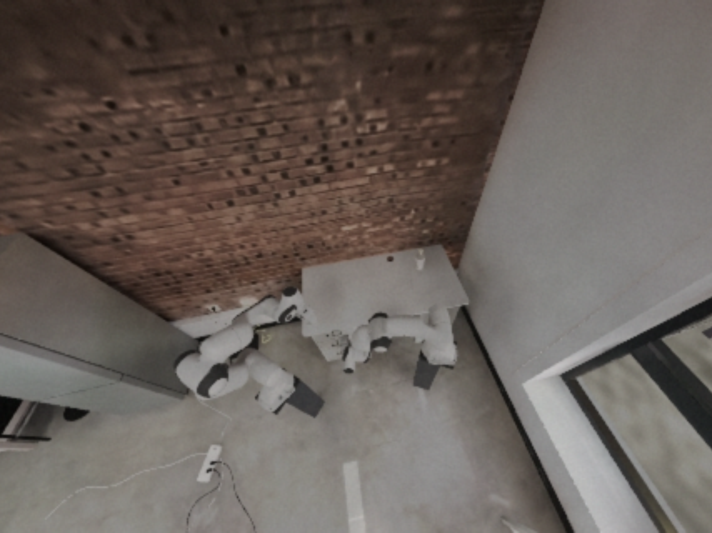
**How far away from the viewer does the white power strip @ (209, 462) sit?**
2.0 metres

**So how far away from us is pixel (45, 348) in this picture?**
1.5 metres

**Which object has the greater depth, pixel (250, 164) or pixel (459, 457)?**
pixel (459, 457)

**how far away is pixel (667, 117) from the camera in this shot**
0.6 metres

**Which of pixel (472, 400) and pixel (195, 177) is at the greater distance from the camera?**
pixel (472, 400)

**Give me the depth of pixel (447, 320).**
1.3 metres

